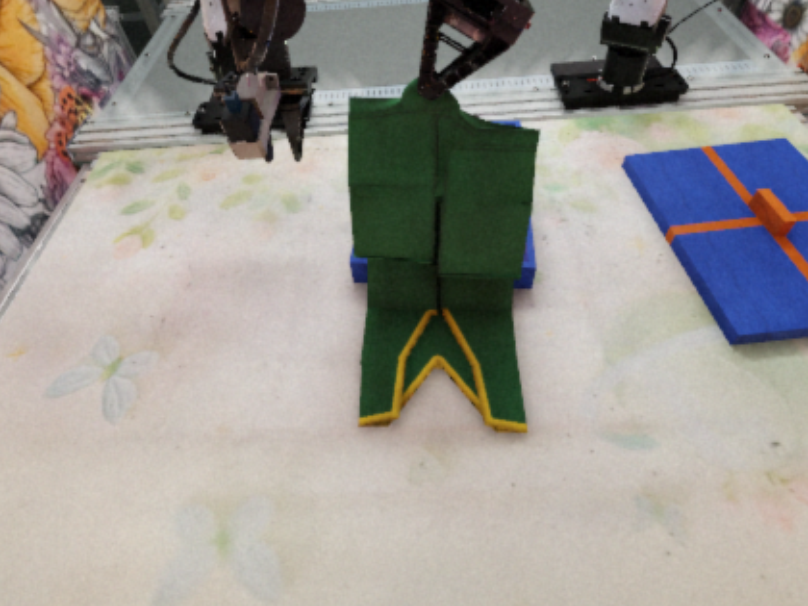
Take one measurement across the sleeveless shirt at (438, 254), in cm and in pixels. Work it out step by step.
True size ≈ 16.3 cm
Edge pixels: (354, 251), (522, 258)
Size in the image = √((522 − 354)² + (258 − 251)²) = 168 px
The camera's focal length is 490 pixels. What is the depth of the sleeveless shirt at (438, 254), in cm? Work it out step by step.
Depth = focal length × true size / size in the image = 490 × 16.3 / 168 = 47.5 cm
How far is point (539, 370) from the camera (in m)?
0.513
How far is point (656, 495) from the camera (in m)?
0.428
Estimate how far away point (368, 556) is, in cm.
41.4
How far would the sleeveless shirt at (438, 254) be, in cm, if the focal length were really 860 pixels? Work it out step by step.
Depth = focal length × true size / size in the image = 860 × 16.3 / 168 = 83.4 cm
